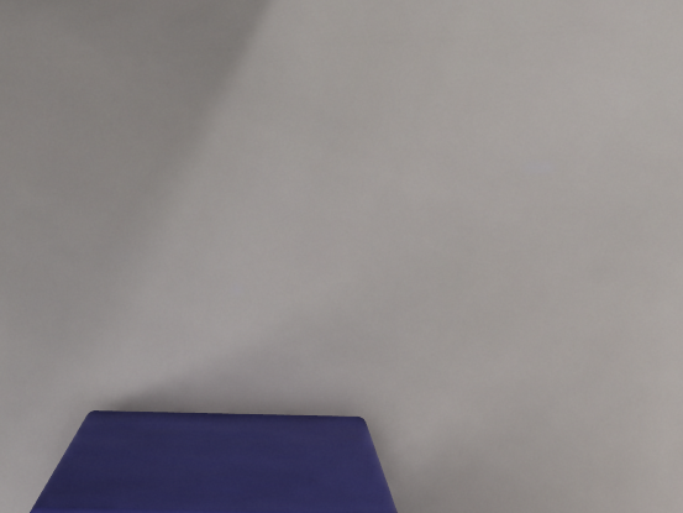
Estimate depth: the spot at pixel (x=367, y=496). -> 17.7 cm
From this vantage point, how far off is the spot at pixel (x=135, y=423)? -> 21.3 cm
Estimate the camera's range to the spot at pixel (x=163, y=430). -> 20.8 cm
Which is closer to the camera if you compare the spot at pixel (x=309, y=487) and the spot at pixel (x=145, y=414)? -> The spot at pixel (x=309, y=487)
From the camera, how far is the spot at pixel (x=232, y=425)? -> 21.4 cm
